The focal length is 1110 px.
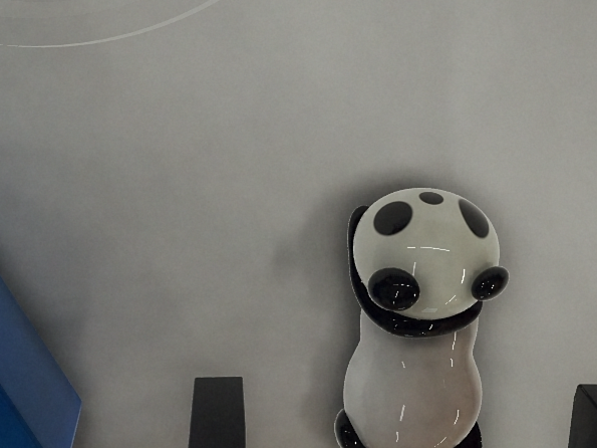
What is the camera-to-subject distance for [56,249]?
195 millimetres

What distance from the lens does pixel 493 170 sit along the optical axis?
19.5 centimetres

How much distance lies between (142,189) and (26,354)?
34mm

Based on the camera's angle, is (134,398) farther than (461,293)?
Yes

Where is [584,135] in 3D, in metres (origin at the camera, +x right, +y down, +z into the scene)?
(0.049, -0.015, 0.194)

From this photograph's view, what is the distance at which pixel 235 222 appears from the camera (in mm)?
195

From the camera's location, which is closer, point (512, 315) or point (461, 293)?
point (461, 293)

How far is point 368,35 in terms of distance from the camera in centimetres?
18.7

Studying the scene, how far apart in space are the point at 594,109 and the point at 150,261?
8.1 cm

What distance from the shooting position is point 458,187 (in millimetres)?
196

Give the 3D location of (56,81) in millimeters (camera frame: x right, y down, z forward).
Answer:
(-41, -24, 186)

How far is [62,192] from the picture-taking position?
0.629ft

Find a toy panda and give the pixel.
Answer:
(424, 270)

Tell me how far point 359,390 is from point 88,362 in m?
0.050

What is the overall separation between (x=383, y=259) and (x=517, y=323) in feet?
0.122

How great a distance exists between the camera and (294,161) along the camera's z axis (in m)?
0.192

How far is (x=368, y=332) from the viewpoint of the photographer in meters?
0.195
